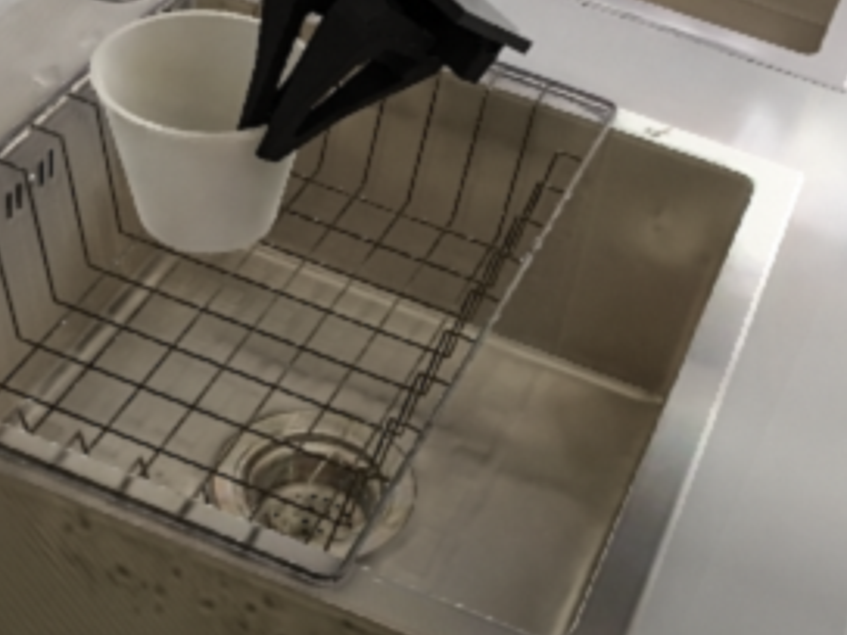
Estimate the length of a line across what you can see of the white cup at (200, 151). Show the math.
Real size ≈ 10.5 cm
Opposite edges: (165, 12), (226, 251)
Size in the image = √((226 − 165)² + (251 − 12)²) = 247 px
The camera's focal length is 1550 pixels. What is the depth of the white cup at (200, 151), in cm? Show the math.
Distance = focal length × real size ÷ size in the image = 1550 × 10.5 ÷ 247 = 65.9 cm
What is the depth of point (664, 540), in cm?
64.1
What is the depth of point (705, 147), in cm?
85.2
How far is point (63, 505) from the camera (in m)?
0.605
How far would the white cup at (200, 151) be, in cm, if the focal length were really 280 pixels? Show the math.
Distance = focal length × real size ÷ size in the image = 280 × 10.5 ÷ 247 = 11.9 cm
